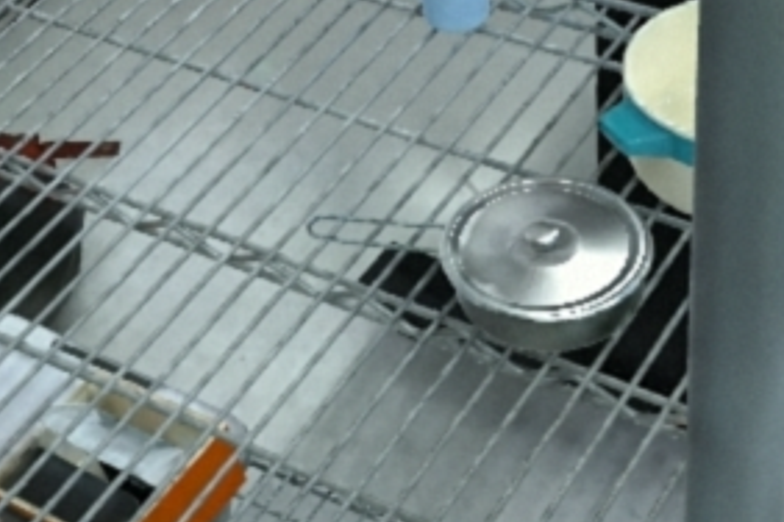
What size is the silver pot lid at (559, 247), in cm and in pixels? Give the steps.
Real size ≈ 9.8 cm
Edge pixels: (439, 247), (647, 247)
Size in pixels = 647 - 439 = 208 px
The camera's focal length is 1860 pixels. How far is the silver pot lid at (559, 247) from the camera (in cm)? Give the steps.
Depth = focal length * real size / size in pixels = 1860 * 9.8 / 208 = 87.6 cm
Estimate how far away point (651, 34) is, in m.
0.97
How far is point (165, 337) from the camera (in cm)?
195.1
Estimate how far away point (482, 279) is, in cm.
88.3
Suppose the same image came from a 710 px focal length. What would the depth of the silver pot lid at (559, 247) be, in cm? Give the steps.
Depth = focal length * real size / size in pixels = 710 * 9.8 / 208 = 33.5 cm
